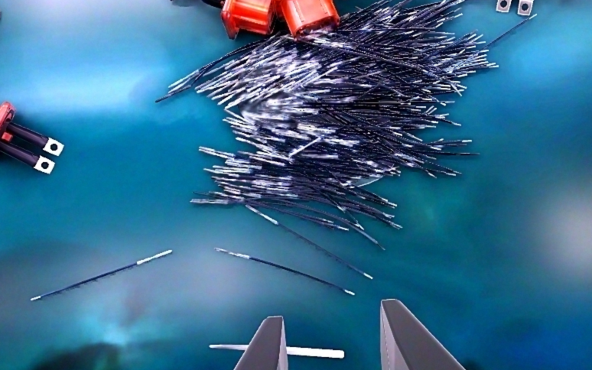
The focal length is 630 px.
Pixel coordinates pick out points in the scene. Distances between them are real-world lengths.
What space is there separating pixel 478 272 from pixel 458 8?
0.18 metres

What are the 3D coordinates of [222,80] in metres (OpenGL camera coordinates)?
(-0.050, 0.071, -0.431)

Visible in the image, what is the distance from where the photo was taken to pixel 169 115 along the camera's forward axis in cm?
42.8

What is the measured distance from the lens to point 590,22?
0.43 metres

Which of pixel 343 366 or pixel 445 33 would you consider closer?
pixel 343 366

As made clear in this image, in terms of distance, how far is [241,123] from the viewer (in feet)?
1.39

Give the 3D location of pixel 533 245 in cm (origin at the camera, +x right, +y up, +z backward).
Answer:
(15.3, -3.9, -40.3)

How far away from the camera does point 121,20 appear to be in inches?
17.35

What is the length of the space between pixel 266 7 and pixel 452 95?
0.14m

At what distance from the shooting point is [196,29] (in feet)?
1.44

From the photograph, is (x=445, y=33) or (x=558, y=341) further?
(x=445, y=33)

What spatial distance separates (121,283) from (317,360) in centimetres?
13.5

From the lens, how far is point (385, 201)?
410mm

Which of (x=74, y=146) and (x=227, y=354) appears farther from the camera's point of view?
(x=74, y=146)

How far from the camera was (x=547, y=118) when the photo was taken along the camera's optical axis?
0.42 meters

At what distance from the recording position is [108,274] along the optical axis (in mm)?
412

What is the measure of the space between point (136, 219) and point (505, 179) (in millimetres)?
245

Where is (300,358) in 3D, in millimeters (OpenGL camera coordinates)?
(3, -109, -398)

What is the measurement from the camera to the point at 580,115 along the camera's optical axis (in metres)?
0.42

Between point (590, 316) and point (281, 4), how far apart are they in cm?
28.1

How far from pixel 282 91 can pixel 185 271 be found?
5.30 inches
